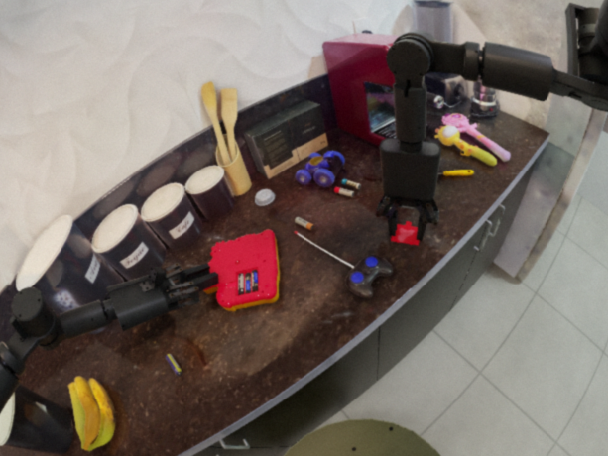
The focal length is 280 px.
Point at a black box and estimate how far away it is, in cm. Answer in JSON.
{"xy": [268, 145], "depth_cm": 71.6}
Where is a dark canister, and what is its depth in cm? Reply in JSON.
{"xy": [211, 206], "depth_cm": 67.7}
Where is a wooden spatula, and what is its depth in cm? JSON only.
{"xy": [231, 106], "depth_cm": 64.4}
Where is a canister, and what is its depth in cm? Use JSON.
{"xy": [59, 419], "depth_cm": 34.0}
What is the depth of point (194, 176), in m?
0.69
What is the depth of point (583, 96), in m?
0.21
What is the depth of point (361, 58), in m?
0.60
